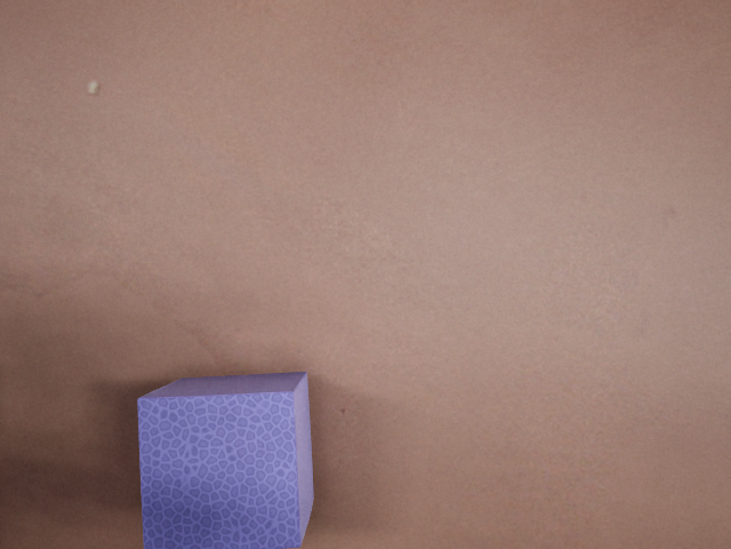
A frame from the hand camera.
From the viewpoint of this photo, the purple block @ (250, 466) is 10.2 in away.
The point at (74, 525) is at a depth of 12.6 in.
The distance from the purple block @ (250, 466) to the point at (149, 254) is 4.6 in.
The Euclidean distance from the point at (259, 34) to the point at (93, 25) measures 3.1 in.
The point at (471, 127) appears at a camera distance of 12.7 in.
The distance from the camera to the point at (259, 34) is 12.7 in.
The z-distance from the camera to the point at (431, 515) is 12.6 in.
